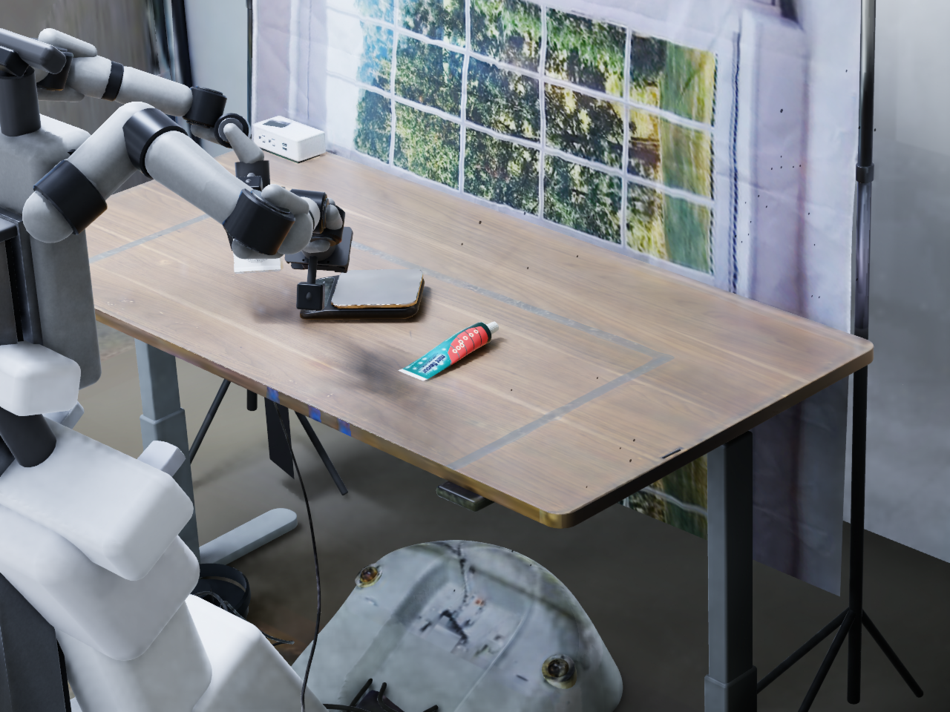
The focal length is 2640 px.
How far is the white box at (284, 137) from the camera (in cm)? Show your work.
True size ≈ 15.8 cm
Endpoints: (251, 126), (325, 152)
Size in pixels = √((325 - 251)² + (152 - 126)²) = 78 px
Depth = focal length × true size / size in pixels = 2640 × 15.8 / 78 = 534.8 cm
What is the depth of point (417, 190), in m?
4.90
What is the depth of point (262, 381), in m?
4.21
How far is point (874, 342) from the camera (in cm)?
523.2
